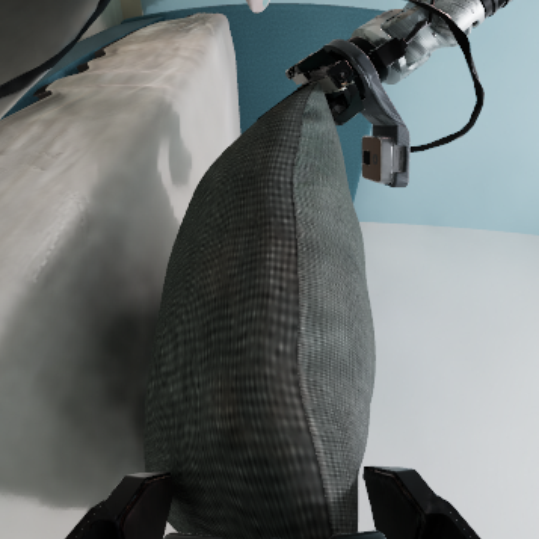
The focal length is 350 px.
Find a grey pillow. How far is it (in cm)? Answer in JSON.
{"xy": [286, 396], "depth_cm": 10.2}
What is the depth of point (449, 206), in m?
1.552
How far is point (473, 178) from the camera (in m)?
1.414
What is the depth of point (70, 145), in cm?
24.6
